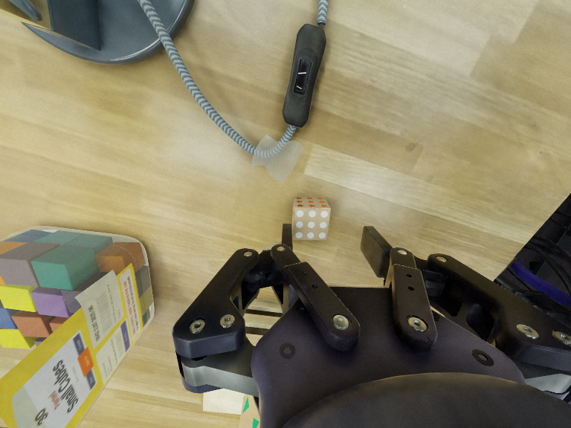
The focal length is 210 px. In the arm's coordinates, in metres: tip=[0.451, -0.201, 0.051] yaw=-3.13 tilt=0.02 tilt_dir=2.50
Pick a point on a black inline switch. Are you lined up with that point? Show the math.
Black inline switch: at (297, 85)
Spot straight below the gripper: (324, 230)
Error right in the image: about -0.027 m
Error up in the image: about 0.106 m
Image right, in the arm's axes = (cos(yaw), sin(yaw)) = (cos(-3.13), sin(-3.13)) = (-1.000, -0.012)
Image up, in the arm's axes = (-sin(yaw), cos(yaw)) = (0.012, -1.000)
Move = error right * image right + error up * image up = -0.027 * (-1.000, -0.012) + 0.106 * (0.012, -1.000) = (0.028, -0.106) m
Goal = tip + move = (0.451, -0.201) + (0.028, -0.106) = (0.479, -0.307) m
Distance to move = sqrt(0.028^2 + (-0.106)^2) = 0.110 m
Lined up (within 0.02 m)? 0.110 >= 0.02, so no
